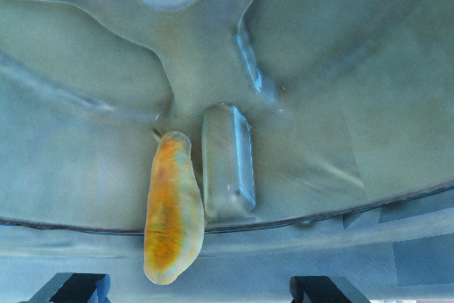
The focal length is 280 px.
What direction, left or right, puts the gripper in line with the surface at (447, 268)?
It's right for the surface at (447, 268).
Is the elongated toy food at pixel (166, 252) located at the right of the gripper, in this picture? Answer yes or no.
no
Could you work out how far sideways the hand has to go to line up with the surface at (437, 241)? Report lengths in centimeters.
Looks like 10.3 cm to the right.
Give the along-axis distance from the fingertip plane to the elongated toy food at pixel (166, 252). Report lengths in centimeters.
About 5.4 cm.
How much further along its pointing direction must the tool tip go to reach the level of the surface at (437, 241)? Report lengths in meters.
About 0.037 m, forward only.
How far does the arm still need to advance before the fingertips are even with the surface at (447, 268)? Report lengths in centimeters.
3.3 cm.
